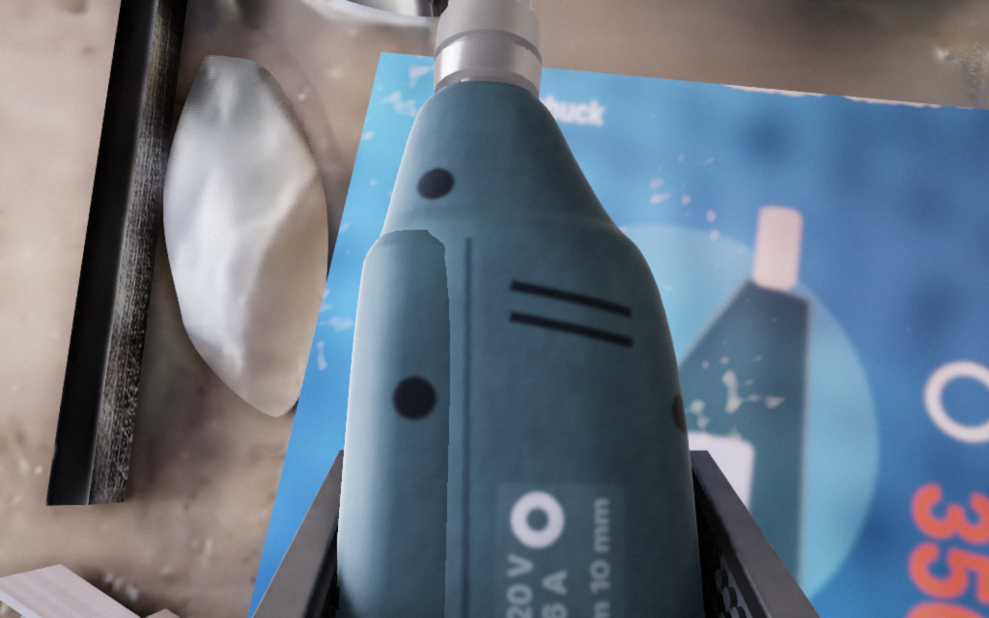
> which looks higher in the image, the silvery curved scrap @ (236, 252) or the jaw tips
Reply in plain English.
The silvery curved scrap @ (236, 252) is higher in the image.
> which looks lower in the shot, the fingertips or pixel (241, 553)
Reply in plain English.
In the shot, pixel (241, 553) appears lower than the fingertips.
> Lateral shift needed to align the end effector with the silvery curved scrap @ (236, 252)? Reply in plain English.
In the left-right direction, the silvery curved scrap @ (236, 252) is displaced from the claw by 9.8cm to the left.
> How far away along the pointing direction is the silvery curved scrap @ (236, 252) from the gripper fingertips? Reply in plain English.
Looking down the gripper's axis, the fingertips are behind the silvery curved scrap @ (236, 252) by 11.2cm.
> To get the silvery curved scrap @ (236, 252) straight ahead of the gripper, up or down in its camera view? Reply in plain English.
In the gripper's camera frame, the direction toward the silvery curved scrap @ (236, 252) is up.
